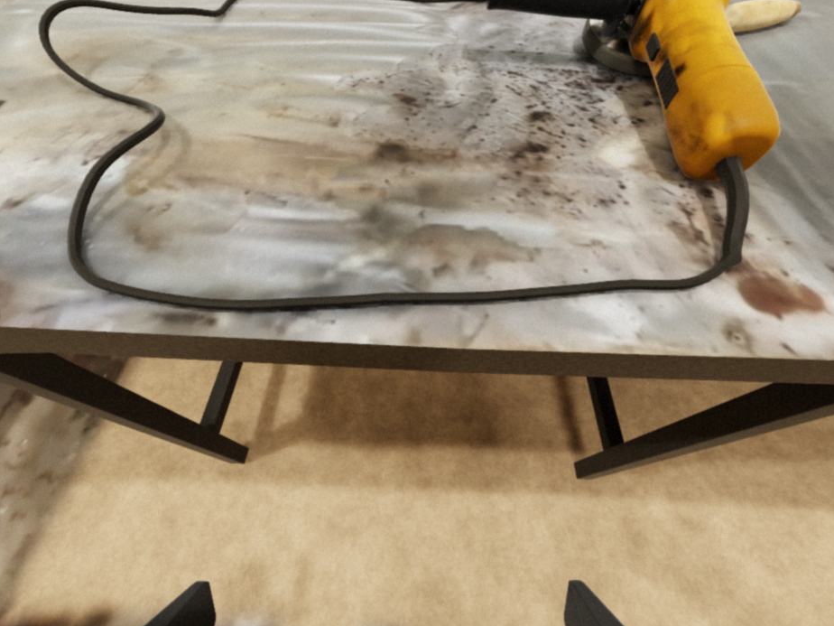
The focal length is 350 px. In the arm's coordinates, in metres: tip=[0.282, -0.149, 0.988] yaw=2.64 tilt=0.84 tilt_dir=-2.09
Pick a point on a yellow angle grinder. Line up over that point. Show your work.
Yellow angle grinder: pixel (707, 62)
Where the gripper would land: (409, 533)
Error right in the image: about 0.246 m
Error up in the image: about 0.335 m
Image right, in the arm's axes = (cos(yaw), sin(yaw)) = (cos(2.64), sin(2.64)) = (-0.877, 0.481)
Image up, in the arm's axes = (-sin(yaw), cos(yaw)) = (-0.481, -0.877)
Move = error right * image right + error up * image up = 0.246 * (-0.877, 0.481) + 0.335 * (-0.481, -0.877) = (-0.377, -0.175) m
New position = tip + move = (0.282, -0.149) + (-0.377, -0.175) = (-0.095, -0.324) m
Distance to move = sqrt((-0.377)^2 + (-0.175)^2) = 0.416 m
Already lined up (within 0.02 m)? 0.416 >= 0.02, so no
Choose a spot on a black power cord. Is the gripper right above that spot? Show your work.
Black power cord: pixel (738, 193)
Where the gripper would land: (409, 533)
Error right in the image: about 0.249 m
Error up in the image: about 0.224 m
Image right, in the arm's axes = (cos(yaw), sin(yaw)) = (cos(2.64), sin(2.64)) = (-0.877, 0.481)
Image up, in the arm's axes = (-sin(yaw), cos(yaw)) = (-0.481, -0.877)
Move = error right * image right + error up * image up = 0.249 * (-0.877, 0.481) + 0.224 * (-0.481, -0.877) = (-0.326, -0.077) m
New position = tip + move = (0.282, -0.149) + (-0.326, -0.077) = (-0.044, -0.226) m
Distance to move = sqrt((-0.326)^2 + (-0.077)^2) = 0.335 m
Lined up (within 0.02 m)? 0.335 >= 0.02, so no
